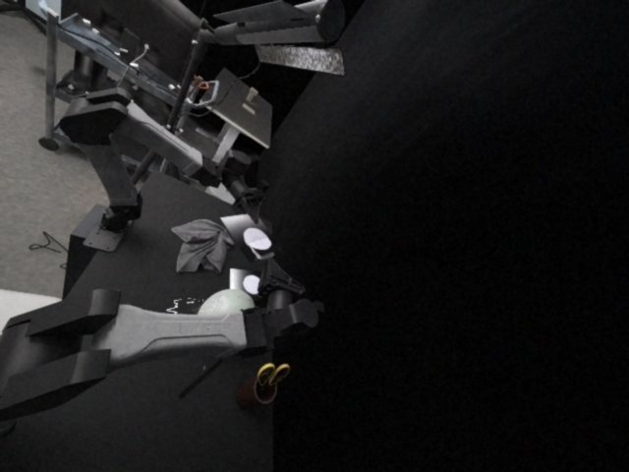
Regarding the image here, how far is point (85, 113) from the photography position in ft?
1.374

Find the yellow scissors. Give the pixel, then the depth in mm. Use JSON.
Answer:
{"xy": [281, 377], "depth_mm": 640}

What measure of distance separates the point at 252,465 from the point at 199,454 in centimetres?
15.2

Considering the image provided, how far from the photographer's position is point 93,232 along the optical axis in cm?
65.0

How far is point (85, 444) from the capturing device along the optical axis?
1.425 ft

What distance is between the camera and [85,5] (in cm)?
113.2

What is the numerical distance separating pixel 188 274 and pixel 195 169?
386mm

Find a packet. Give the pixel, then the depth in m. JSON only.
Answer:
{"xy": [244, 225], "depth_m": 0.598}

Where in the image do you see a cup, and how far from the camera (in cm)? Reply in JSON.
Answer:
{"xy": [247, 389], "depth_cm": 61.9}

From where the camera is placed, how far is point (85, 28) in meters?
1.273

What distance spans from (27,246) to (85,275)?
1.045 meters

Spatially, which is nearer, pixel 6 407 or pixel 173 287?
pixel 6 407

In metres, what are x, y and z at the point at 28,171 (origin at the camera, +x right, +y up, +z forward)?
(-1.760, 0.397, 1.327)

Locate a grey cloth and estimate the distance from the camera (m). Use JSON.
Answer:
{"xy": [213, 244], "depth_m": 0.897}

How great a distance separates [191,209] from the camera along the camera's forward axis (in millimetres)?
943

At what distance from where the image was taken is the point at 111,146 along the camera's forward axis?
1.643ft

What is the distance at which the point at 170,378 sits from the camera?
57.8cm

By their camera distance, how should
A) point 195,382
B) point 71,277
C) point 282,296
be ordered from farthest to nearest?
point 71,277
point 195,382
point 282,296

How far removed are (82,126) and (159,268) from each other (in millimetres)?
440

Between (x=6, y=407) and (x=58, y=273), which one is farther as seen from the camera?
(x=58, y=273)

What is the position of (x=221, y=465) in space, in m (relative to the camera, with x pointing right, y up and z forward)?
(-0.235, -0.581, 0.545)
